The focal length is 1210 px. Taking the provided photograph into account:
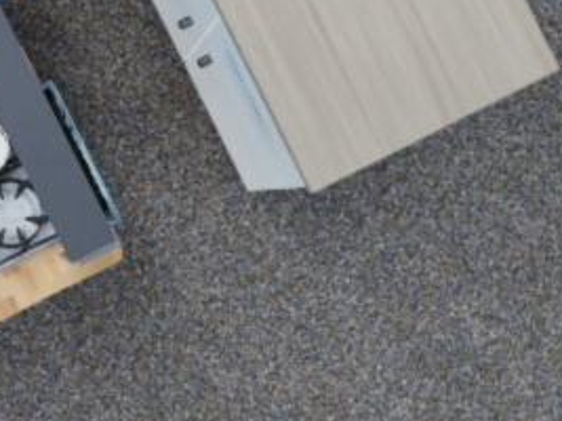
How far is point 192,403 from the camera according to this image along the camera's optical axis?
2500mm

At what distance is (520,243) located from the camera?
8.566 ft

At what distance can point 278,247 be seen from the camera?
252.8 centimetres

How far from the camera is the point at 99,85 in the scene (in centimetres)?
246.4

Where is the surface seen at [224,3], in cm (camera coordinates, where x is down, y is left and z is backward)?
(-30.8, 8.5, -180.8)

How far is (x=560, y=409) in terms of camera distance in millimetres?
2627

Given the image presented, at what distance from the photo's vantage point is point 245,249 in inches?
99.06

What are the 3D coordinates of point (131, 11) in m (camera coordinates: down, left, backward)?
(-0.410, 0.306, -2.474)

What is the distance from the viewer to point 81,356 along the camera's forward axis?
8.074 feet

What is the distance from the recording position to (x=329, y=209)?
254.5 centimetres

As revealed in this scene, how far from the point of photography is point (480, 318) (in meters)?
2.598

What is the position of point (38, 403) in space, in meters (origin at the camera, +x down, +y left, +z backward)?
(0.398, 0.496, -2.447)
